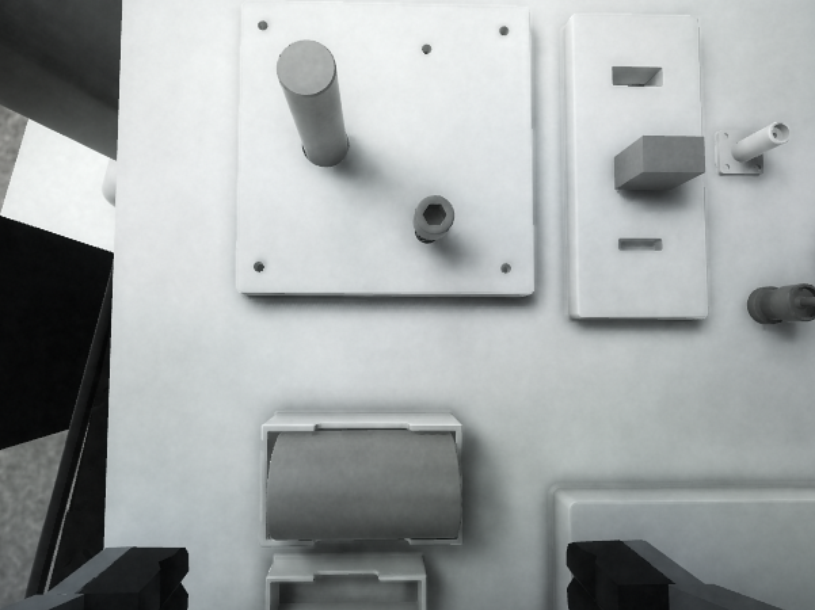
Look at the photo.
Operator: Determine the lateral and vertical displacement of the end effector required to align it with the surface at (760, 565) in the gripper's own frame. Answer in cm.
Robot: Right by 13.3cm, then down by 2.9cm.
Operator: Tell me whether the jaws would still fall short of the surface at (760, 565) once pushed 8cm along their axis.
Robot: Nope.
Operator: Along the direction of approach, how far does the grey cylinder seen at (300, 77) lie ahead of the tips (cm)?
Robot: ~1.7cm.
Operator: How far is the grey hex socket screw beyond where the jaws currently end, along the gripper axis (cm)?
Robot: ~4.4cm.
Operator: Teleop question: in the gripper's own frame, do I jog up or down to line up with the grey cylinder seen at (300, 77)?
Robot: Up.
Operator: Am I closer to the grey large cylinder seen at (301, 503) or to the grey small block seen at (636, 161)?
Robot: The grey large cylinder.
